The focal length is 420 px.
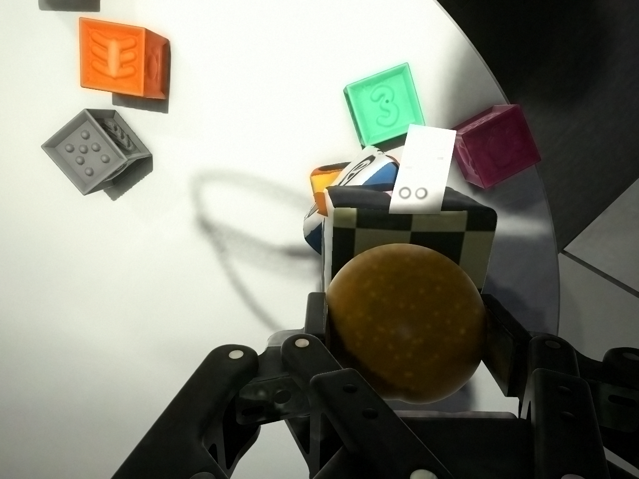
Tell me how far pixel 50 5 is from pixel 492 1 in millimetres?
1012

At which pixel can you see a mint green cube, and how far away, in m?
(386,95), 0.350 m

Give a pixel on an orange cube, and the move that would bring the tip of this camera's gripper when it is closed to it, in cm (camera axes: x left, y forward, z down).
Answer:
(110,58), offset (20.4, 17.1, -17.8)

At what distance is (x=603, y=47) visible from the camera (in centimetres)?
106.0

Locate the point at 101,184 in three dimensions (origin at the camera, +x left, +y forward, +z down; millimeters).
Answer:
(209, 400, -53)

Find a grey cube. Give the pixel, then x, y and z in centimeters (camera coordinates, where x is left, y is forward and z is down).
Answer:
(86, 142), at (20.5, 36.7, -8.5)

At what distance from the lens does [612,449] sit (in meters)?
0.116

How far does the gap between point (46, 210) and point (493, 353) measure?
0.457 m

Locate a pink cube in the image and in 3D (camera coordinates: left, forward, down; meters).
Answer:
(498, 139), at (-0.154, 0.358, -0.086)

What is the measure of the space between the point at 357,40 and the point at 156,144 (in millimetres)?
219

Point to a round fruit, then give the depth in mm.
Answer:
(397, 294), 134 mm

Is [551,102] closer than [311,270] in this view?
No

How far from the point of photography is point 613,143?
1.126 meters

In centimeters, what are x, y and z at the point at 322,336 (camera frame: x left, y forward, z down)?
(-0.1, 13.0, 3.0)

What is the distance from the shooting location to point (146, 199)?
431mm

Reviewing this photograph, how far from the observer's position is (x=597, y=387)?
114mm

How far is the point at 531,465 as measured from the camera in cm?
8.2

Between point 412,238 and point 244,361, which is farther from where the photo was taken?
point 412,238

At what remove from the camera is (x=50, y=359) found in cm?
48.8

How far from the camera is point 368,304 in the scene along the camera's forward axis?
0.136 m

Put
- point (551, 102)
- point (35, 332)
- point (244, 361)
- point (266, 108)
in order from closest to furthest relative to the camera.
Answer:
point (244, 361) < point (266, 108) < point (35, 332) < point (551, 102)

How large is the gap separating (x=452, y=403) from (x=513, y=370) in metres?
0.408
